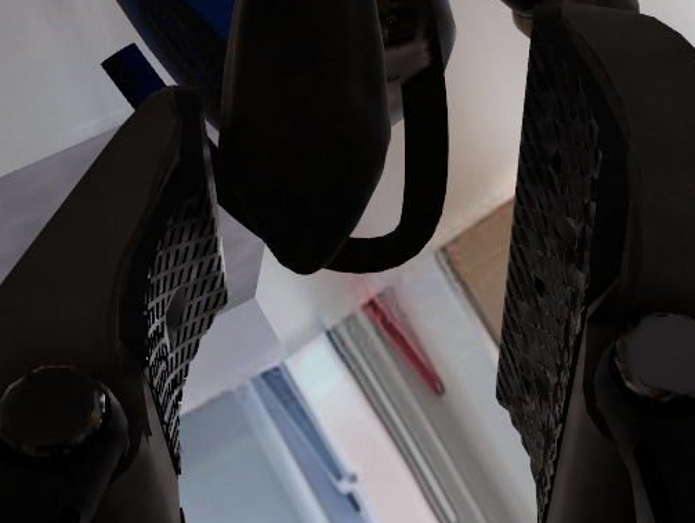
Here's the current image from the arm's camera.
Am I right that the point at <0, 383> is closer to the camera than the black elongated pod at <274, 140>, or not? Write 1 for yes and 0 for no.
1
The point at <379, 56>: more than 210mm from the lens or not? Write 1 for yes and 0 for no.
0
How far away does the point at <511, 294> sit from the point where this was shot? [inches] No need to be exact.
Roughly 5in from the viewpoint.
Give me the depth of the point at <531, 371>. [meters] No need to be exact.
Close to 0.13m.
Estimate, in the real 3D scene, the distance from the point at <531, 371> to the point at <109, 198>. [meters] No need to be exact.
Straight line: 0.05m.
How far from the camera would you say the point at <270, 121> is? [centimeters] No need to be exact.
Estimated at 12cm.
